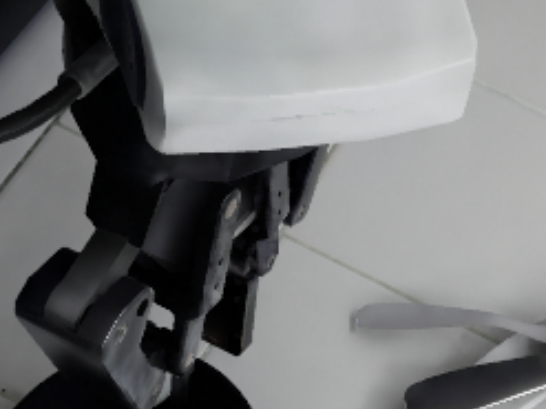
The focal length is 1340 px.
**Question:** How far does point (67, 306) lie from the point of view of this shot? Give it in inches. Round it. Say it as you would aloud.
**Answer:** Thirteen inches.

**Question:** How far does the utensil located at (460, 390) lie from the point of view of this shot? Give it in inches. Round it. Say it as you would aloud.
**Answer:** Nineteen inches.

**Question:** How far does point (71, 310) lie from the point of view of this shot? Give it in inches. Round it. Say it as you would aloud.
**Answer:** Thirteen inches.

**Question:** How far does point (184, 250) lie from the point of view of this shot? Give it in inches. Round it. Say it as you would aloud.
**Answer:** Fourteen inches.

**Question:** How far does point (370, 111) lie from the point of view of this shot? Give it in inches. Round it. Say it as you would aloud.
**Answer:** Ten inches.

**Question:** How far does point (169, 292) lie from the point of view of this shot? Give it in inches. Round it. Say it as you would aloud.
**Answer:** Fifteen inches.

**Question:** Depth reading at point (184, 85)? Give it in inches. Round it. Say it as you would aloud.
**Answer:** Nine inches.

